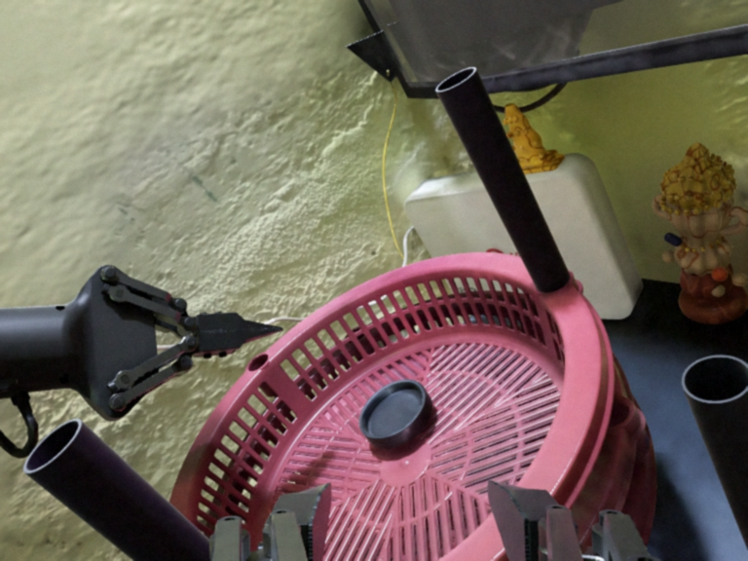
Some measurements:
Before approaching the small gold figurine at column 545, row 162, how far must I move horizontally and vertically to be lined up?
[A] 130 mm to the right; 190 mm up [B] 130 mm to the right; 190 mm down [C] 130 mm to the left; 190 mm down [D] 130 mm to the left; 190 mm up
[A]

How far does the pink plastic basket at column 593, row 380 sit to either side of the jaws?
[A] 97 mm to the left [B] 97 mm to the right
[B]

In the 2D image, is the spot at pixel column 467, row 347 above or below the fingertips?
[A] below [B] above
[B]

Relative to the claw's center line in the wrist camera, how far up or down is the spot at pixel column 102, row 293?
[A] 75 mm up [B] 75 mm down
[A]

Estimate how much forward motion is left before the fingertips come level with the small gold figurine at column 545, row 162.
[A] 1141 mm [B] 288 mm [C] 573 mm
[B]

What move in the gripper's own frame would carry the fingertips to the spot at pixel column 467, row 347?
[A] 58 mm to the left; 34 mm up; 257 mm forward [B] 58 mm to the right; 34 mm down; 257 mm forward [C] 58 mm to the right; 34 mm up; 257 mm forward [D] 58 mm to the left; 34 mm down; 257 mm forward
[C]

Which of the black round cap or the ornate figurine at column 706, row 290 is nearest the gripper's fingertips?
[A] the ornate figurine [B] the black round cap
[B]

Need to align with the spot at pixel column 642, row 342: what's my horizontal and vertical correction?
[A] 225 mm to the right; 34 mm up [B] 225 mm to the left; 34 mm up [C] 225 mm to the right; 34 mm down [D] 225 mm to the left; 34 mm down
[A]

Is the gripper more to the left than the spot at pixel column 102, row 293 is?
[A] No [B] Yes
[A]

